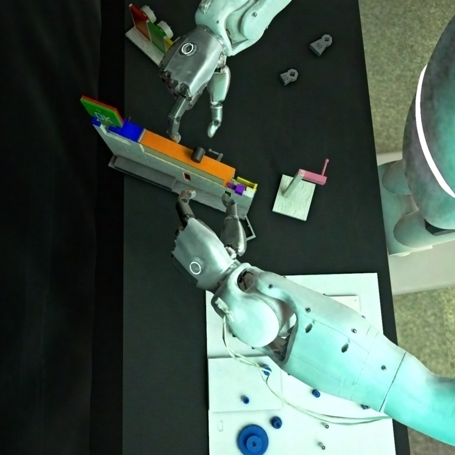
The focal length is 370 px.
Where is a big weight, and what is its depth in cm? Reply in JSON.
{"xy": [318, 45], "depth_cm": 93.2}
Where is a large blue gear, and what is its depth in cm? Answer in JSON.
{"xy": [259, 434], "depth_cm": 76.2}
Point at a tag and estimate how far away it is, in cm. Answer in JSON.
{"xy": [99, 109], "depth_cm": 65.2}
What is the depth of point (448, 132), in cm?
51.9
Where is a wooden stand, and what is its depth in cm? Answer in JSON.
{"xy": [287, 202], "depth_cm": 86.0}
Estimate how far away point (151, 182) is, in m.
0.857
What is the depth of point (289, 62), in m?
0.935
